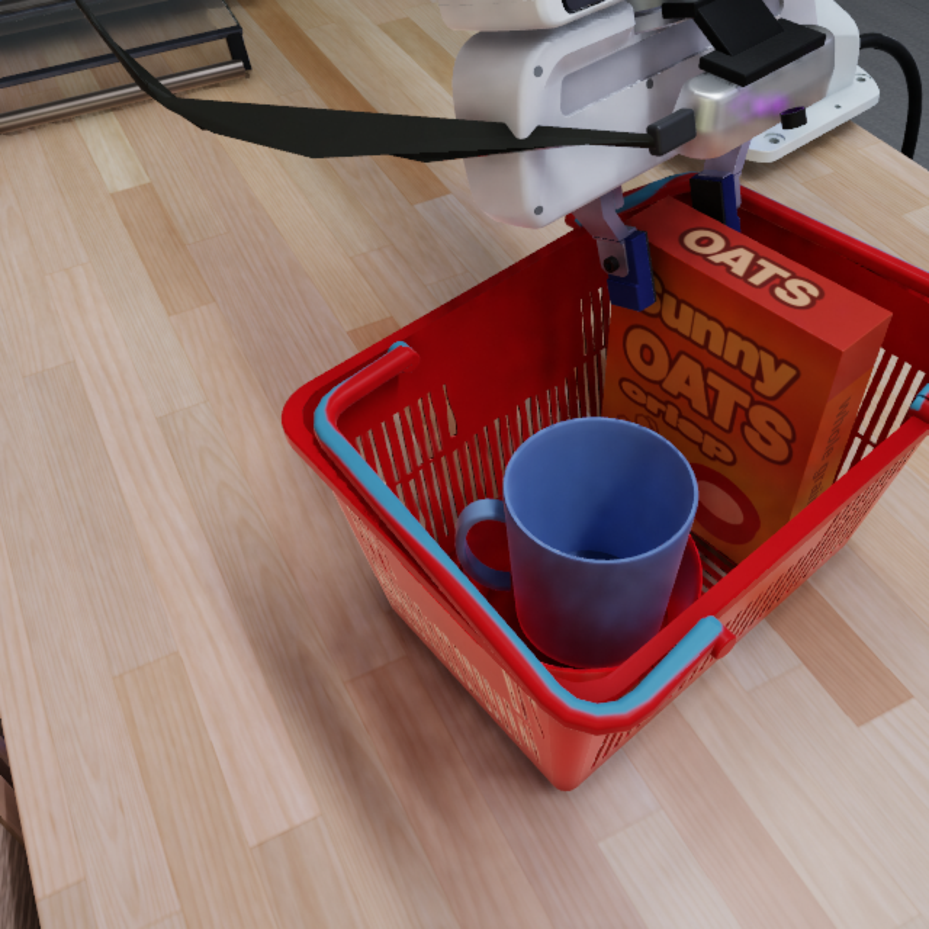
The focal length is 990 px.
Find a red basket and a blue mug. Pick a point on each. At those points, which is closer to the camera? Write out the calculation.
Red basket: pixel (504, 367), depth ≈ 52.4 cm
Blue mug: pixel (595, 606), depth ≈ 45.2 cm
Compare the depths: 45.2 < 52.4
Closer to the camera: blue mug
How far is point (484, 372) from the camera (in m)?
0.52
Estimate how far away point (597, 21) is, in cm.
38.3
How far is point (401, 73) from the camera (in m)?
0.95
